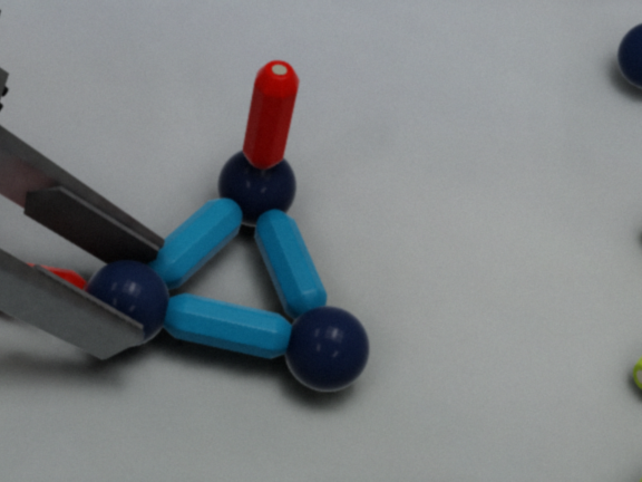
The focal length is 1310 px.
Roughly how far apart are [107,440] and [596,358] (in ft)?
0.702

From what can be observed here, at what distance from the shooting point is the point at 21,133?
1.867ft

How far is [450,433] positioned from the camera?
52.9cm

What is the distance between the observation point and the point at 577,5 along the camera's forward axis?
696 mm

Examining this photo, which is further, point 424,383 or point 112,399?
point 424,383

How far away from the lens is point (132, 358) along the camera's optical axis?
51.7cm

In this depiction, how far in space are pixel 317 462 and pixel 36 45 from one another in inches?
9.33

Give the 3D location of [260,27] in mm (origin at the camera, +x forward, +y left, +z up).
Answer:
(637, 30, 104)

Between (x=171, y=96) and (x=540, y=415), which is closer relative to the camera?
(x=540, y=415)

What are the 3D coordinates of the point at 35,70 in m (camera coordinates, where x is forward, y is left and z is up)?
(0.591, 0.130, 0.077)

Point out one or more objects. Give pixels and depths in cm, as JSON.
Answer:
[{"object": "red stick", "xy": [270, 109], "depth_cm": 51.2}, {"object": "dark blue ball", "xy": [327, 339], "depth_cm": 50.3}, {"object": "blue stick", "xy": [202, 325], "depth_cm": 50.6}]

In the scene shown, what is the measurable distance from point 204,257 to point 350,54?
0.161 meters

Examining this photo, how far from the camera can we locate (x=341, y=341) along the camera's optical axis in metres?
0.503

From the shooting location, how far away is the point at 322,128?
23.93 inches

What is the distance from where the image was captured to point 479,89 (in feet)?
2.114

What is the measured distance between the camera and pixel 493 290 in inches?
22.65

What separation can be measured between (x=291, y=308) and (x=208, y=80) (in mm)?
139

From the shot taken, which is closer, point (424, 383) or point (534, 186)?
point (424, 383)
